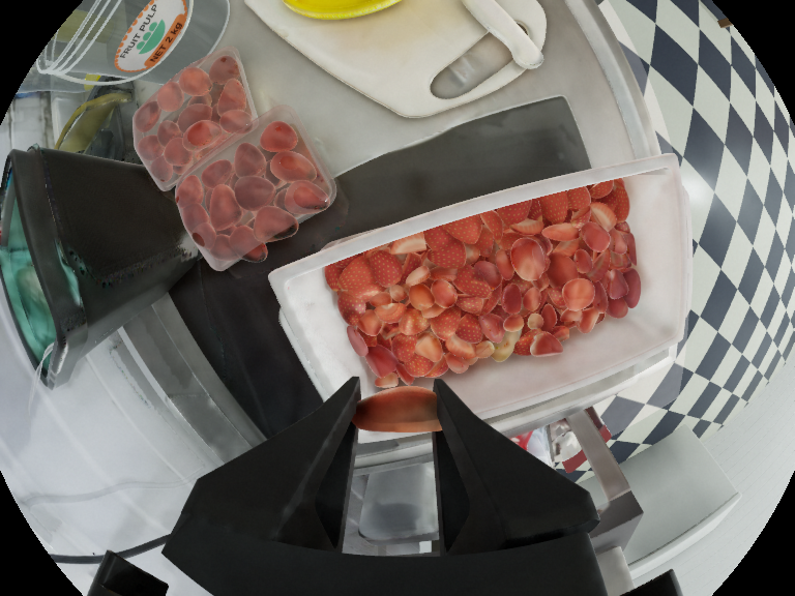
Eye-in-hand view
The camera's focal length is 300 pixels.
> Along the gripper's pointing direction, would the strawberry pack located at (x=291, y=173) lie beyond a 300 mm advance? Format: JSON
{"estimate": false}
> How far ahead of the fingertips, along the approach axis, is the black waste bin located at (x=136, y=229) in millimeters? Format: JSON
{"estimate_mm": 114}
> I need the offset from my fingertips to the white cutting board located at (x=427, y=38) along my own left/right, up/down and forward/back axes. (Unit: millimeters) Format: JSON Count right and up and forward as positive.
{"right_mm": 23, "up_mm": 212, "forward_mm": 195}
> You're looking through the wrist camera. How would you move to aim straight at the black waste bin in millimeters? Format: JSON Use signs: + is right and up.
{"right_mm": -246, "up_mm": 55}
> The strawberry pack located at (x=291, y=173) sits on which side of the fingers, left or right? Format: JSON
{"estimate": "left"}
